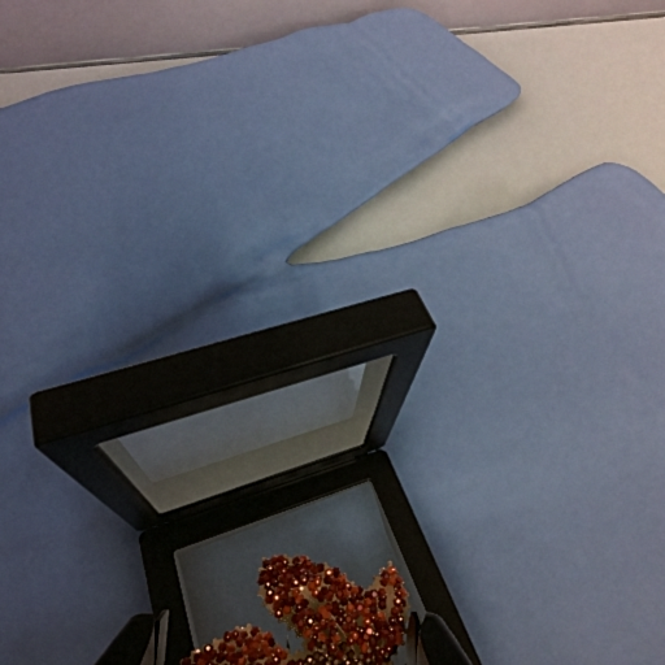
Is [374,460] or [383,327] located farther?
[374,460]

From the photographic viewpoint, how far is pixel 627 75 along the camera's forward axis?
28.4 cm

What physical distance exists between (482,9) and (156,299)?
284mm

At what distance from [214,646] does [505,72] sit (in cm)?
28.8

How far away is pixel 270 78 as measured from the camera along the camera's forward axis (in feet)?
0.844

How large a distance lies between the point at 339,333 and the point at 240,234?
11.4 centimetres

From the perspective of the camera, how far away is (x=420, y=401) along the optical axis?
16.7 cm

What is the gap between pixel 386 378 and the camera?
0.112 m

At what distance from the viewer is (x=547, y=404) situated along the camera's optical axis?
17.1 cm

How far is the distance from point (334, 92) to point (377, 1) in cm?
9.4

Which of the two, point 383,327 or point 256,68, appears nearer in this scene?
point 383,327

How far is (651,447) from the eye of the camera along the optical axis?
0.169 meters

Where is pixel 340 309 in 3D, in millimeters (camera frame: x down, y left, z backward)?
(-4, -2, -98)

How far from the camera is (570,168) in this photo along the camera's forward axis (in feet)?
0.796

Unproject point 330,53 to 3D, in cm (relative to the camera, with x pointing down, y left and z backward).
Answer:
(-14.1, 0.1, -27.0)

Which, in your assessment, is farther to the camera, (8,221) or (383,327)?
(8,221)

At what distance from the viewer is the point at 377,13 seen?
0.285 metres

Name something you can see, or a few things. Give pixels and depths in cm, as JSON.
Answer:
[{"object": "red orange brooch", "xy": [307, 598], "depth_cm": 9.5}]
